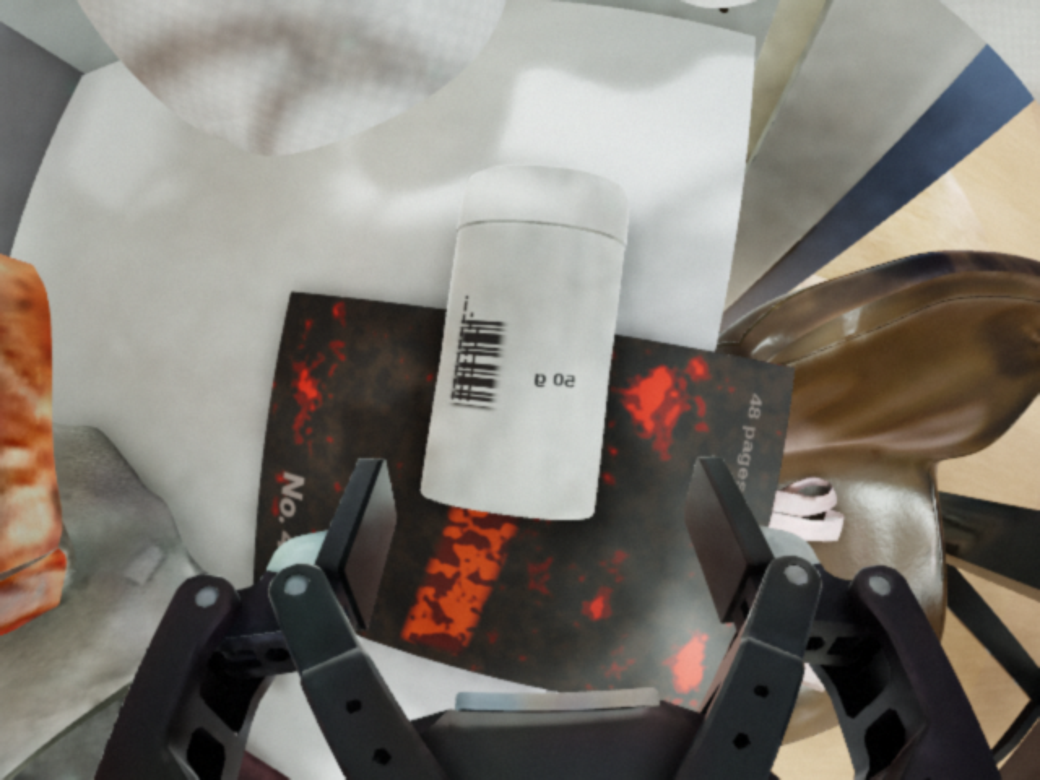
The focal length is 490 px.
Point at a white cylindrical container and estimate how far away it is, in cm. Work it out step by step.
Location: (537, 355)
Edges: (445, 329), (612, 350)
Apparent size = √((612 - 445)² + (350 - 329)²) = 168 px
Physical size ≈ 5.3 cm
Depth = focal length × physical size / apparent size = 490 × 5.3 / 168 = 15.5 cm
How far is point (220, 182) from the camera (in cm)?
21.8
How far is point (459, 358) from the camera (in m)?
0.150
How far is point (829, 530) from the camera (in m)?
0.521
